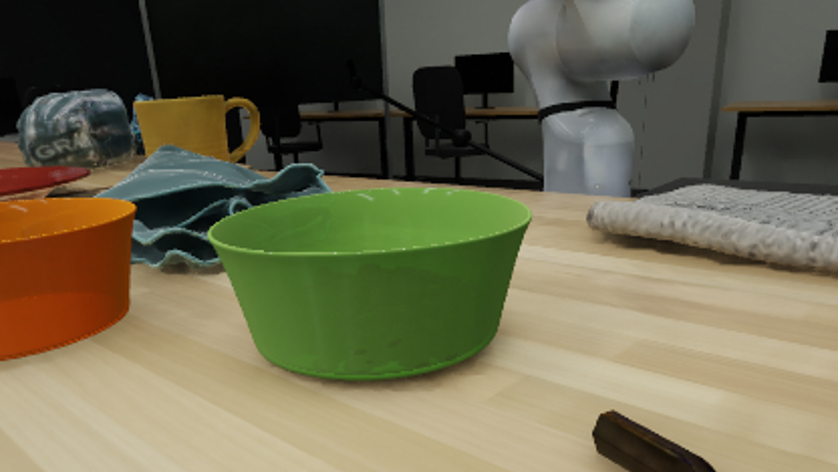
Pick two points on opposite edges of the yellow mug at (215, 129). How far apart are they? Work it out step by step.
Physical size ≈ 12.6 cm
Edge pixels: (141, 129), (259, 129)
Size in pixels = 259 - 141 = 118 px
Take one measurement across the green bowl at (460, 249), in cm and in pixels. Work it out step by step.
Physical size ≈ 9.5 cm
Edge pixels: (236, 295), (513, 273)
Size in pixels = √((513 - 236)² + (295 - 273)²) = 278 px
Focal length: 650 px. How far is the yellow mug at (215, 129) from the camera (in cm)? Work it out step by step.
Depth = focal length × physical size / size in pixels = 650 × 12.6 / 118 = 69.4 cm
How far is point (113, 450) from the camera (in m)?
0.188
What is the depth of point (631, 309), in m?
0.277
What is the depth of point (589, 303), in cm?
28.8
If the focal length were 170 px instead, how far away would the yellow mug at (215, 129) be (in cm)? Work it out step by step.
Depth = focal length × physical size / size in pixels = 170 × 12.6 / 118 = 18.2 cm
